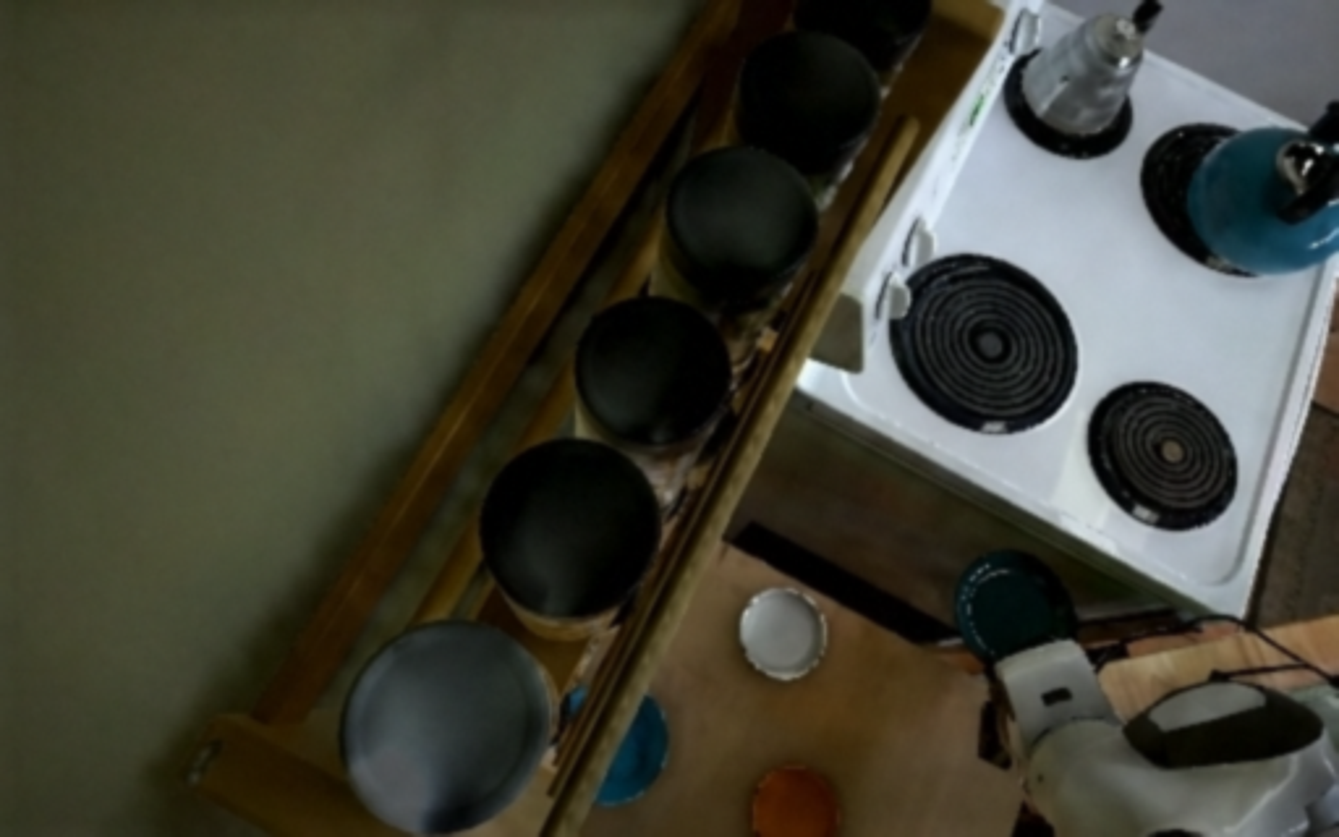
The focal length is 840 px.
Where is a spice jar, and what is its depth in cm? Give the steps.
Pixel: (417, 746)
Endpoints: (372, 654), (516, 797)
Apparent size = √((516 - 372)² + (797 - 654)²) = 203 px
True size ≈ 4.2 cm
Depth = focal length · true size / apparent size = 840 · 4.2 / 203 = 17.4 cm
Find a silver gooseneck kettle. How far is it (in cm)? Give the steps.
Pixel: (1081, 95)
Endpoints: (1041, 52), (1119, 107)
Apparent size = √((1119 - 1041)² + (107 - 52)²) = 95 px
True size ≈ 12.8 cm
Depth = focal length · true size / apparent size = 840 · 12.8 / 95 = 113.2 cm
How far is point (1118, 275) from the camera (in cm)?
111.2
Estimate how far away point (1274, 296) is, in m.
1.127
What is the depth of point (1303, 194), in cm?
99.8
